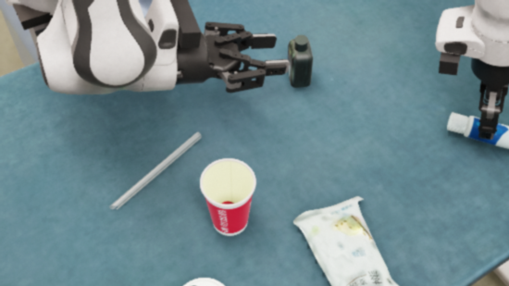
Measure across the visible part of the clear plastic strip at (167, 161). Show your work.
Actual size ≈ 17.9 cm
Edges: (112, 209), (200, 134)
Size in pixels = sqrt((200 - 112)^2 + (209 - 134)^2) = 116 px
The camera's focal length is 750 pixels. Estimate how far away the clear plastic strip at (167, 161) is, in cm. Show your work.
Depth = focal length * actual size / size in pixels = 750 * 17.9 / 116 = 115.7 cm
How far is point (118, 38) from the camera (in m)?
0.867
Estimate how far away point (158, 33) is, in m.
0.992
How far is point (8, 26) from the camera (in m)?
1.849
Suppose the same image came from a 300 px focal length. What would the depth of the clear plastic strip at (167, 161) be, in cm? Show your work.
Depth = focal length * actual size / size in pixels = 300 * 17.9 / 116 = 46.3 cm
